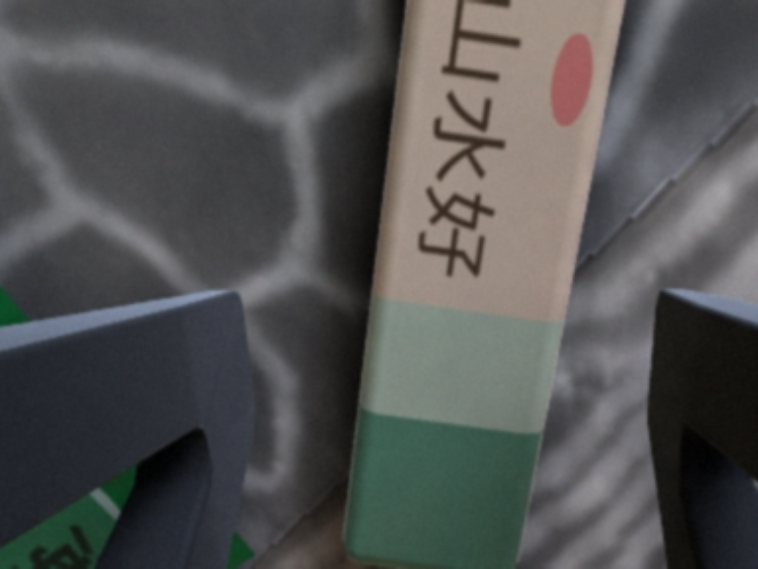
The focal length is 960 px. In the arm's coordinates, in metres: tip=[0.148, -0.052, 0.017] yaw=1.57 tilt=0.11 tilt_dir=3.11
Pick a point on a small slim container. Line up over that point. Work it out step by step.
Small slim container: at (445, 293)
Spot straight below the gripper: (453, 324)
Error right in the picture ≈ -0.001 m
Error up in the picture ≈ 0.003 m
Picture right, in the arm's axes = (cos(yaw), sin(yaw)) = (cos(1.57), sin(1.57)) = (0.001, 1.000)
Picture up, in the arm's axes = (-sin(yaw), cos(yaw)) = (-1.000, 0.001)
Move = error right * picture right + error up * picture up = -0.001 * (0.001, 1.000) + 0.003 * (-1.000, 0.001) = (-0.003, -0.001) m
New position = tip + move = (0.148, -0.052) + (-0.003, -0.001) = (0.145, -0.053) m
Distance to move = sqrt((-0.003)^2 + (-0.001)^2) = 0.003 m
Lined up before the move (within 0.02 m)? 0.003 < 0.02, so yes
